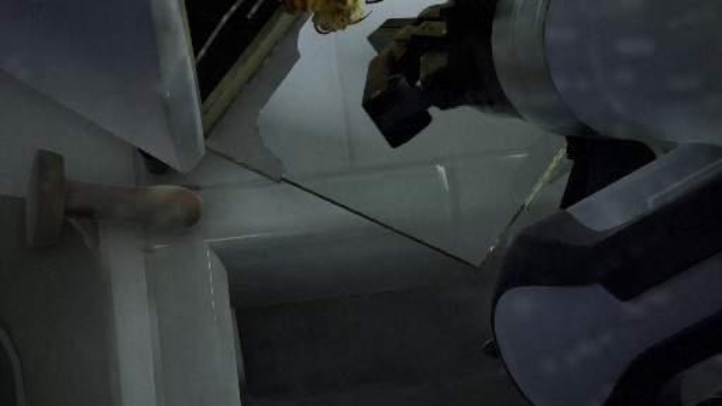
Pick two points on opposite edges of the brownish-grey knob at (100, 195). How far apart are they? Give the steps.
Real size ≈ 8.7 cm
Edge pixels: (27, 195), (197, 195)
Size in pixels = 197 - 27 = 170 px
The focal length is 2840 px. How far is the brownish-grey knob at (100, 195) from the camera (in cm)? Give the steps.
Depth = focal length * real size / size in pixels = 2840 * 8.7 / 170 = 145.3 cm
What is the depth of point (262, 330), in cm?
156.4
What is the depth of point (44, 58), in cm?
142.9
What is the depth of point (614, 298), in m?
1.094
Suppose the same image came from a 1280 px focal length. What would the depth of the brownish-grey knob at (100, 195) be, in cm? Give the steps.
Depth = focal length * real size / size in pixels = 1280 * 8.7 / 170 = 65.5 cm
